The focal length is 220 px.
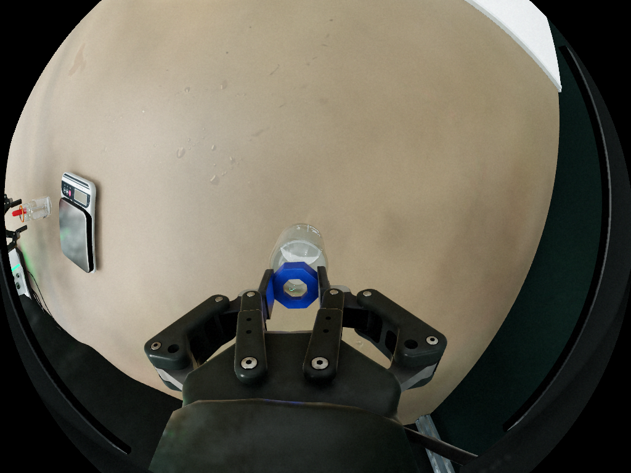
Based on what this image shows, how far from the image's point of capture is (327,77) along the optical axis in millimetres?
251

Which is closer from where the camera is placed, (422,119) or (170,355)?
(170,355)

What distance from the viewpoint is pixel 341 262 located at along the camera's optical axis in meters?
0.328

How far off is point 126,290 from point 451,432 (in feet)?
3.263

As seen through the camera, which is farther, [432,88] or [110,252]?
[110,252]

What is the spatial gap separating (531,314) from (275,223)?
0.649m

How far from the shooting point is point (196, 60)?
227 millimetres

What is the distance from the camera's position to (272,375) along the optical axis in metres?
0.067

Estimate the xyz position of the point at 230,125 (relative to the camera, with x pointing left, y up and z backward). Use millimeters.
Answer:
(118, 155, -264)

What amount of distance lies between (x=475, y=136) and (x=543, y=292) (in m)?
0.433

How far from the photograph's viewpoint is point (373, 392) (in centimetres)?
5.9

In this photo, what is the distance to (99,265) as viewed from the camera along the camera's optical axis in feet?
1.023

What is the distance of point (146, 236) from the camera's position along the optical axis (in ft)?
0.989

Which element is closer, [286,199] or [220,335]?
[220,335]

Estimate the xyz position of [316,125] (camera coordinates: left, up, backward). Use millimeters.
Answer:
(-1, 150, -271)

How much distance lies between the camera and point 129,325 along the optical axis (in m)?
0.356

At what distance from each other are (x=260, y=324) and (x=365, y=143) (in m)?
0.270

